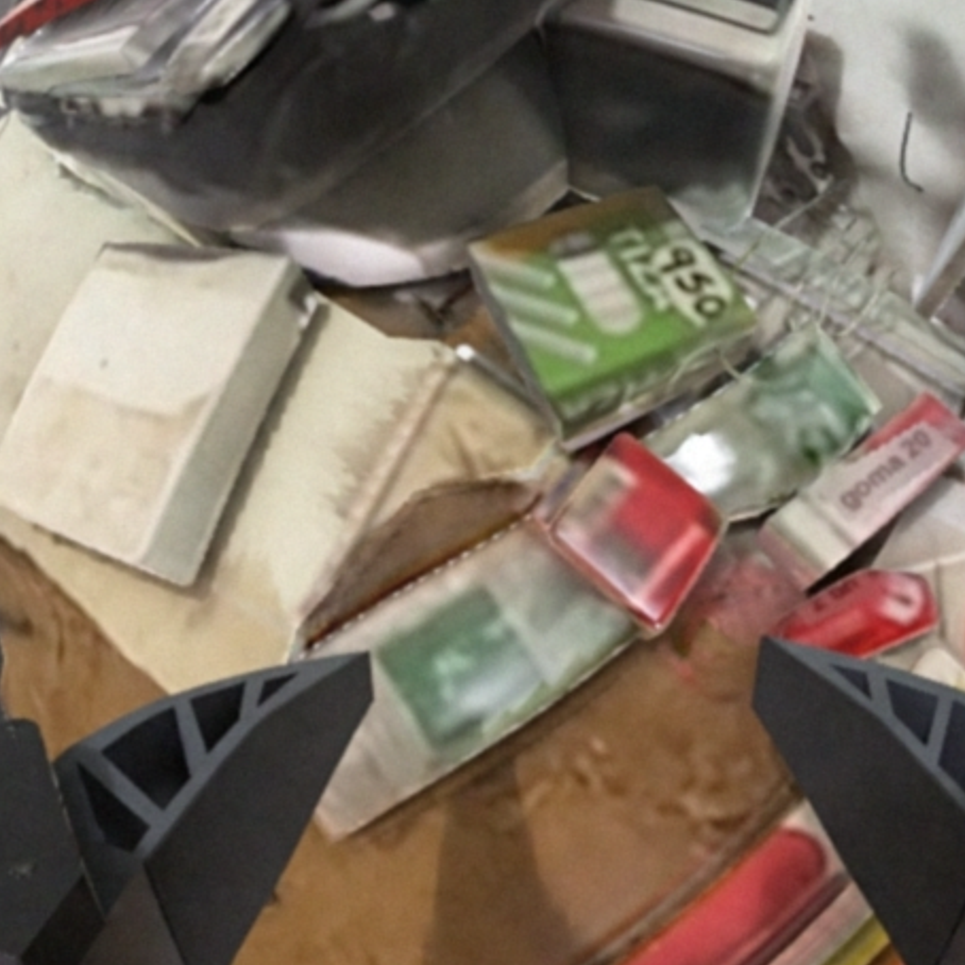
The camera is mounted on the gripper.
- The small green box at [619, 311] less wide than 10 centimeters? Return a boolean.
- true
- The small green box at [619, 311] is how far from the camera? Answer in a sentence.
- From the look of it, the small green box at [619, 311] is 20.5 centimeters from the camera.
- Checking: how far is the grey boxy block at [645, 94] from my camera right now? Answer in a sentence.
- The camera depth at the grey boxy block at [645, 94] is 19.5 centimeters.
